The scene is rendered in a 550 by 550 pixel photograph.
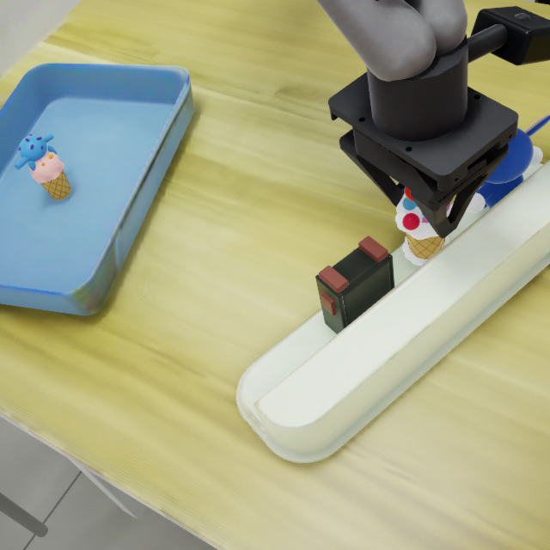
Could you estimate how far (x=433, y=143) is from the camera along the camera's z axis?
0.418 metres

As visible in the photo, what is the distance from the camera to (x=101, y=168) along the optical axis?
27.37 inches

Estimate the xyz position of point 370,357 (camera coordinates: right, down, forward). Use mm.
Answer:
(62, 54, 470)

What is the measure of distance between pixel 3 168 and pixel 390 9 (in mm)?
480

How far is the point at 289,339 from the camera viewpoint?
0.531m

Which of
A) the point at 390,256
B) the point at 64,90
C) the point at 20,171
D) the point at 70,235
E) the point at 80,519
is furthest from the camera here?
the point at 80,519

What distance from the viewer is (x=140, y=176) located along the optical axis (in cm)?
61.8

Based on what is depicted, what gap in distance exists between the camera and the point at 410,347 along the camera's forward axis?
0.478 meters

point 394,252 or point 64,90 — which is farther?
point 64,90

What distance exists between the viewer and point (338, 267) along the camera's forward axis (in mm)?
489

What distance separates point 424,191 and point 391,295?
9.3cm

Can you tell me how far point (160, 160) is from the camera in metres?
0.655

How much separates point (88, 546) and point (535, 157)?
1.037m

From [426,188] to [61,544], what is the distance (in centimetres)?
108.7

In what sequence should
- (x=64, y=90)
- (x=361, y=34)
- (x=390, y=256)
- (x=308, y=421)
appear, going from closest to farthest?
(x=361, y=34) < (x=308, y=421) < (x=390, y=256) < (x=64, y=90)

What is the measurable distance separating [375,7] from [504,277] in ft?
0.755

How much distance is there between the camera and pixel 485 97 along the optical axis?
43.2 cm

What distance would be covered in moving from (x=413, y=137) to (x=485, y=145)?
0.040 metres

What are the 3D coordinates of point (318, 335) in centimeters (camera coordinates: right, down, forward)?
(3.2, 4.4, 52.9)

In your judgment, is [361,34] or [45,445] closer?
[361,34]

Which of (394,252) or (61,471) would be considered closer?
(394,252)

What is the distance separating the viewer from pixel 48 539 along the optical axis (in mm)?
1269

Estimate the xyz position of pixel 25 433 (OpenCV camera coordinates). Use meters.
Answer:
(-0.487, 0.310, 1.407)
